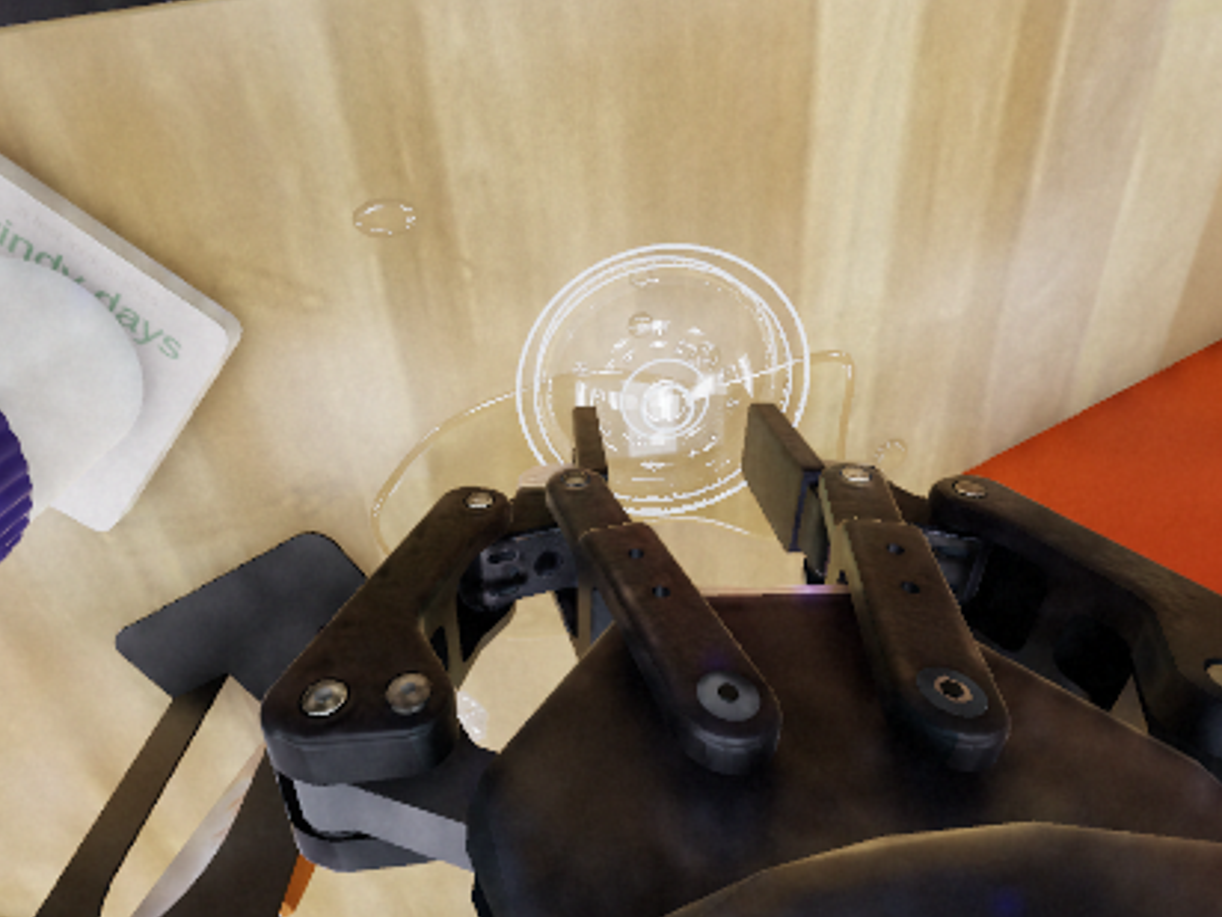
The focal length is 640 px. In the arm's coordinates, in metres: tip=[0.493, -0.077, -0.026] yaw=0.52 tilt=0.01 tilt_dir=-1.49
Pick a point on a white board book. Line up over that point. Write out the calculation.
White board book: pixel (176, 369)
Where the gripper would land: (654, 397)
Error right in the image ≈ -0.154 m
Error up in the image ≈ 0.005 m
Image right, in the arm's axes = (cos(yaw), sin(yaw)) = (cos(0.52), sin(0.52)) = (0.868, 0.497)
Image up, in the arm's axes = (-sin(yaw), cos(yaw)) = (-0.497, 0.868)
Move = error right × image right + error up × image up = -0.154 × (0.868, 0.497) + 0.005 × (-0.497, 0.868) = (-0.136, -0.072) m
New position = tip + move = (0.493, -0.077) + (-0.136, -0.072) = (0.357, -0.149) m
Length of the move = √((-0.136)² + (-0.072)²) = 0.154 m
Lined up to begin with (within 0.02 m)? 0.154 ≥ 0.02, so no
